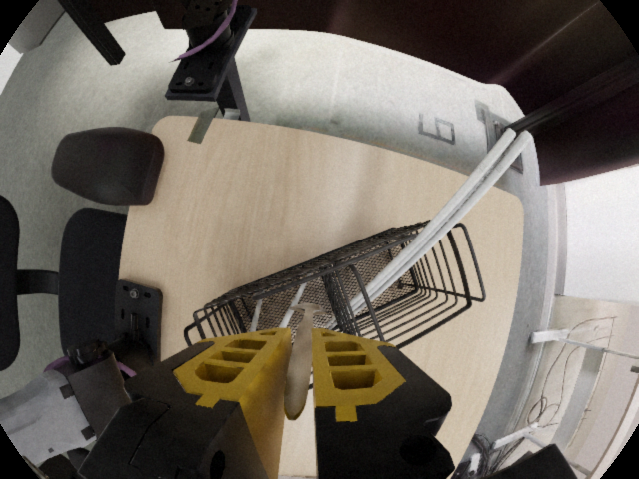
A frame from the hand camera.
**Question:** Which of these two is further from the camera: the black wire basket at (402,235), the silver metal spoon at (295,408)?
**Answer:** My answer is the black wire basket.

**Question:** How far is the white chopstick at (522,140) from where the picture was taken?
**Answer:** Estimated at 118 mm.

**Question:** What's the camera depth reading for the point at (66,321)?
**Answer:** Approximately 397 mm.

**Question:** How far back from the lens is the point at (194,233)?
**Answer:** I'd say 276 mm.

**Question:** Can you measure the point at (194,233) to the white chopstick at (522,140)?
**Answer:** About 326 mm apart.

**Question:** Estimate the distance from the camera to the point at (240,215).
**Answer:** Around 284 mm.

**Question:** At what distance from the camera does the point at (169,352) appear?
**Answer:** I'd say 263 mm.

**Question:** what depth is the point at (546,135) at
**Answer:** The camera is 811 mm from the point at (546,135).

